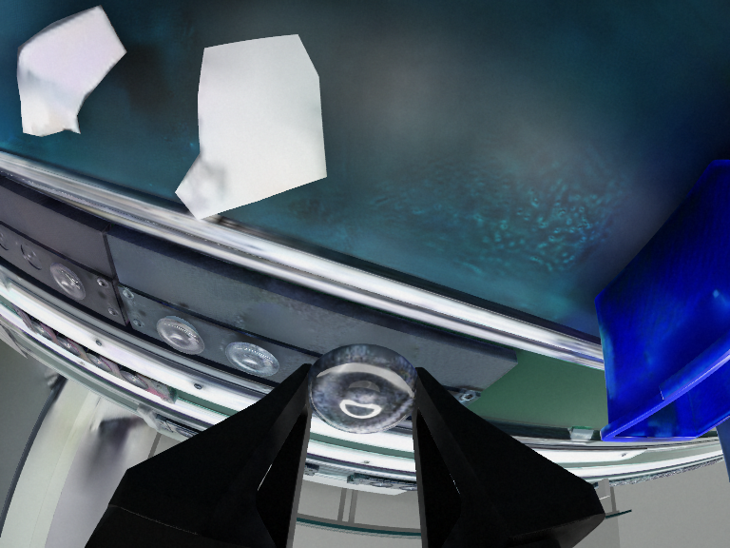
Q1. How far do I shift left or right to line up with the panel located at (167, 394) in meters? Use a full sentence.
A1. Seen from the wrist camera, the panel located at (167, 394) is offset from the fingertips by 0.226 m to the left.

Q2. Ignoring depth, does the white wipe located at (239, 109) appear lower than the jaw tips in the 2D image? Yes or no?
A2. No.

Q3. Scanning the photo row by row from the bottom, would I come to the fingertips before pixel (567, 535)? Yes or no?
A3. No.

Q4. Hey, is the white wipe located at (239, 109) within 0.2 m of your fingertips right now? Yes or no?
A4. yes

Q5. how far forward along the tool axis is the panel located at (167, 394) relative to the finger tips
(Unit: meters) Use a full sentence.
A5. Along the gripper's pointing direction, the panel located at (167, 394) lies ahead of the fingertips by 0.143 m.

